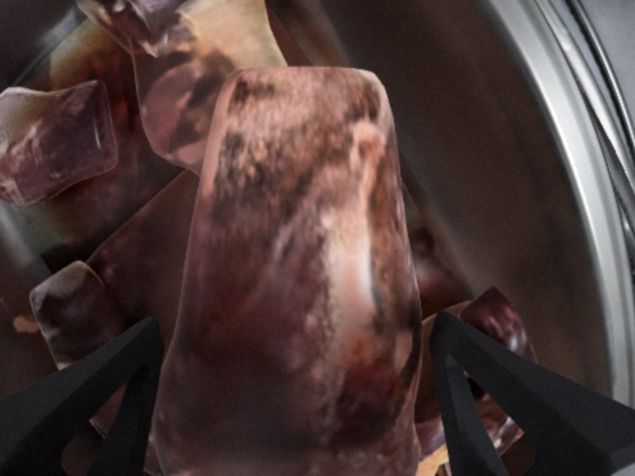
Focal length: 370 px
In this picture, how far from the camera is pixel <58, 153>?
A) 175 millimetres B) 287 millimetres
A
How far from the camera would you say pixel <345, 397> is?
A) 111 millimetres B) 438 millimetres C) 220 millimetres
A
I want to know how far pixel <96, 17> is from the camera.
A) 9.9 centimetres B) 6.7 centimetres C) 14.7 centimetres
C
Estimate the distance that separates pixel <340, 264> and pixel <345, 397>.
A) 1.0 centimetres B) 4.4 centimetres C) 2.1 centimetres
B
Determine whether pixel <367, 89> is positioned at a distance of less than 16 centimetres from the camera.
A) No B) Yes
B
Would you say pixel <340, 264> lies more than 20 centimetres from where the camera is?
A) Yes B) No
B
